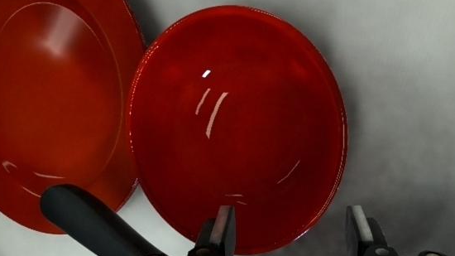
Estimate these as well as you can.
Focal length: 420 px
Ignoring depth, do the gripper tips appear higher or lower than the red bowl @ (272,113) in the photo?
lower
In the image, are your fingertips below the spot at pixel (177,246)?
no
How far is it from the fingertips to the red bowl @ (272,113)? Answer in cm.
12.3
